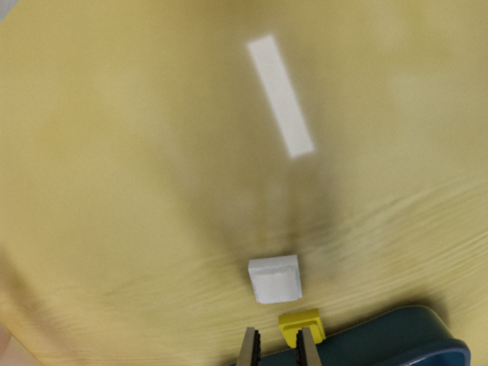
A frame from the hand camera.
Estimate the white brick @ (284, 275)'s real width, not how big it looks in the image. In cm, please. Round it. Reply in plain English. The estimated width of the white brick @ (284, 275) is 3 cm.
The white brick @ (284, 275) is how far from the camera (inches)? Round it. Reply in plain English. From the viewpoint of this photo, the white brick @ (284, 275) is 7 in away.
